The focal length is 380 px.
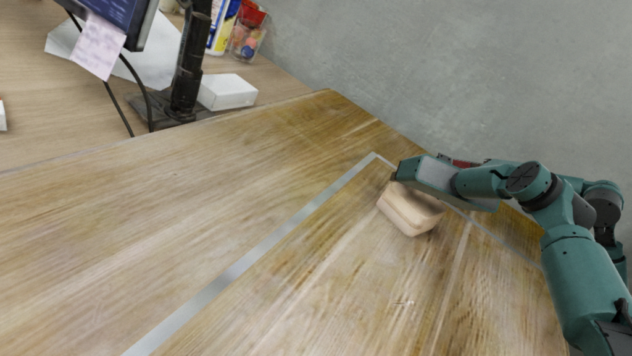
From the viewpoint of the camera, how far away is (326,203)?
0.651 meters

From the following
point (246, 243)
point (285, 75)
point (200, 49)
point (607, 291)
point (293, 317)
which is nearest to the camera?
point (607, 291)

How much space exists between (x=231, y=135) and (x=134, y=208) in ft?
0.860

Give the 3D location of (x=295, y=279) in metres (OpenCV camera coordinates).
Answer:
(-0.026, 0.130, 0.486)

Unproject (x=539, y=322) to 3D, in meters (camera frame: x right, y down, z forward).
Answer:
(0.380, 0.245, 0.644)

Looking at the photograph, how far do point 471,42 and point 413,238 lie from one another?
55.7cm

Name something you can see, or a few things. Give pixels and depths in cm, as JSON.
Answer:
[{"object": "clear cup", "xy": [244, 33], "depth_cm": 106.0}, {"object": "small white box", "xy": [230, 94], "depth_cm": 81.4}]

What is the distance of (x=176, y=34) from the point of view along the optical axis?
105.9cm

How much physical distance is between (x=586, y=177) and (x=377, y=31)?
2.095 feet

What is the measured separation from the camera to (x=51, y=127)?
574mm

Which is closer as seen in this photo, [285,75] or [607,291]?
[607,291]

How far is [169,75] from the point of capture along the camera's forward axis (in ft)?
2.807

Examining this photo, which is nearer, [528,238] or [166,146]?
[166,146]

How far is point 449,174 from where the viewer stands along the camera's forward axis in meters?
0.595

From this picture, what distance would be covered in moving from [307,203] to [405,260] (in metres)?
0.185

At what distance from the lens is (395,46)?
3.380 ft

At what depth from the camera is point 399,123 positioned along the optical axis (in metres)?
1.087

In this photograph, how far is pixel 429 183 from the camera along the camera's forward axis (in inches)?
23.08
